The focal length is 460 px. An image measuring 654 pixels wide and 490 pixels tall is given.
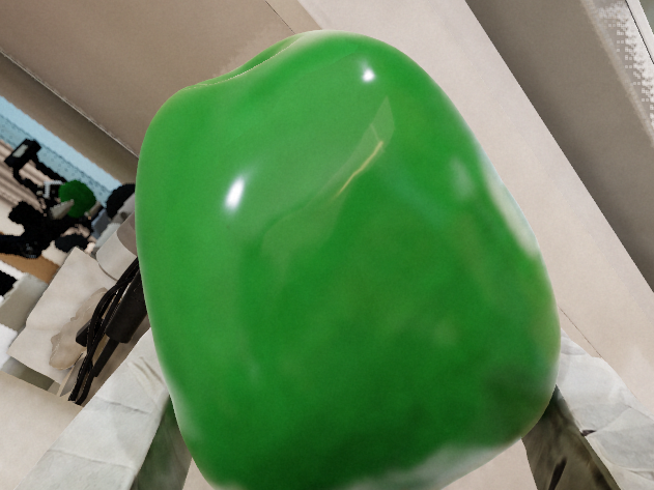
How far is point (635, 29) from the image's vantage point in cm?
23.8

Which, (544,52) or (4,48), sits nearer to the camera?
(544,52)

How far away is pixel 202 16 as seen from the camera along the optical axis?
0.215 metres

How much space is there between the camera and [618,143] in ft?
0.908

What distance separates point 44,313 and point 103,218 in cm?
14.3

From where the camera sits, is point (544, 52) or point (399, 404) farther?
point (544, 52)

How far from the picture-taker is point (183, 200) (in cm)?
6.1

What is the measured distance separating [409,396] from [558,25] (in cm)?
24.0

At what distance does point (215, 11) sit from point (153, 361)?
17.3cm

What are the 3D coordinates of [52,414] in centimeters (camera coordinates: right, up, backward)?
(-22.2, -13.7, -37.2)

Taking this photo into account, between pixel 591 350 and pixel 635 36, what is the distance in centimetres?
18.1

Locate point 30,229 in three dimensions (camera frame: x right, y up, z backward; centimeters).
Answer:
(-38.1, 2.0, -59.2)

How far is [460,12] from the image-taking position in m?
0.208

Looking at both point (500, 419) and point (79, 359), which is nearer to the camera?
point (500, 419)

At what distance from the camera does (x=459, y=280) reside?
0.062 meters

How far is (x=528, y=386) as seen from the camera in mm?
72

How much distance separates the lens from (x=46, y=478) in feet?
0.216
